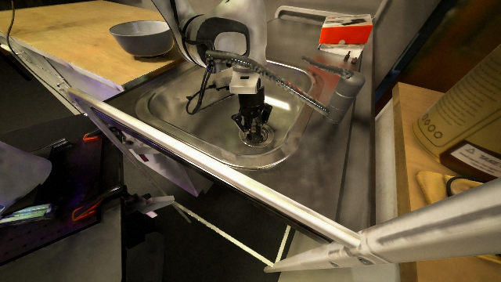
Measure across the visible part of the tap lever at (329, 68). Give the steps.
Real size ≈ 8.5 cm
Edges: (306, 61), (352, 76)
Size in pixels = √((352 − 306)² + (76 − 61)²) = 48 px
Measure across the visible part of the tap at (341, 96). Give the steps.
Real size ≈ 4.3 cm
Edges: (333, 91), (352, 102)
Size in pixels = √((352 − 333)² + (102 − 91)²) = 22 px
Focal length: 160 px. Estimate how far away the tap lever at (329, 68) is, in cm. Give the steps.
Depth = focal length × real size / size in pixels = 160 × 8.5 / 48 = 28.3 cm
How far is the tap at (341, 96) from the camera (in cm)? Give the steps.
Depth = focal length × real size / size in pixels = 160 × 4.3 / 22 = 31.3 cm
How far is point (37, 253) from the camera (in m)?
0.30
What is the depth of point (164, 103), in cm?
42.8
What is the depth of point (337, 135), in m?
0.32
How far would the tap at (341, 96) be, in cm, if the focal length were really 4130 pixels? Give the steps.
Depth = focal length × real size / size in pixels = 4130 × 4.3 / 22 = 807.2 cm
